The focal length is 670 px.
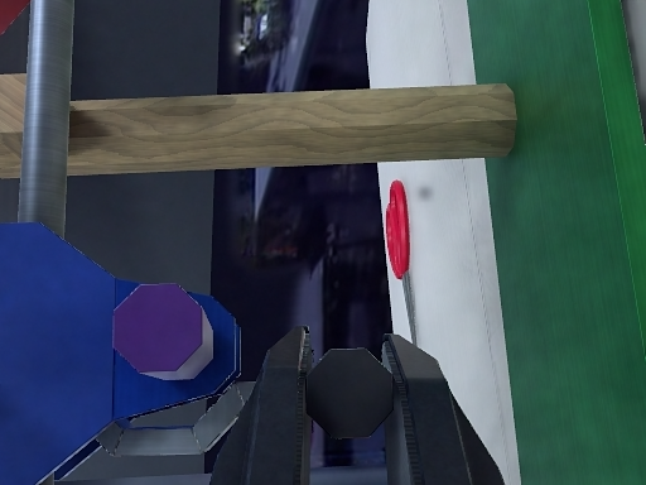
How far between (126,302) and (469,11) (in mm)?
221

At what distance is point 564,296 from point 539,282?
0.021 meters

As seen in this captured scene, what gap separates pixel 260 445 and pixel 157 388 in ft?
0.208

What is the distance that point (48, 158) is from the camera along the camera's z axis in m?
0.168

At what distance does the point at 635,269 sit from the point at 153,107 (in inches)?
6.20

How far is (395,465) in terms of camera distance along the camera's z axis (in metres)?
0.111

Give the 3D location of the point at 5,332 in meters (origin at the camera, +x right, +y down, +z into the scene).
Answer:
(-0.071, 0.020, 0.150)

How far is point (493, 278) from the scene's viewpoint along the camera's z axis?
302mm

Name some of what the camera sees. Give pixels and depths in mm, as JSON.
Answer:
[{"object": "red scissors", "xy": [401, 246], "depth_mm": 543}, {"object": "black rod", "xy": [358, 379], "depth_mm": 107}]

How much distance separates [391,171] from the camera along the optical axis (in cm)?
64.0

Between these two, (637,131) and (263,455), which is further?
(637,131)

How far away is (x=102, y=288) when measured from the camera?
0.154m

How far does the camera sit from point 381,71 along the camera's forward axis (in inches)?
26.91

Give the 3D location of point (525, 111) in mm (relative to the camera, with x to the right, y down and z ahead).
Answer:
(66, -43, 218)

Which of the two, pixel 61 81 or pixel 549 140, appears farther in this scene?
pixel 549 140

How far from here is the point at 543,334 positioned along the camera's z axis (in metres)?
0.210

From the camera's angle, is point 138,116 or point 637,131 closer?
point 637,131

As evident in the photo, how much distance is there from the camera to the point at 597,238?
0.551ft
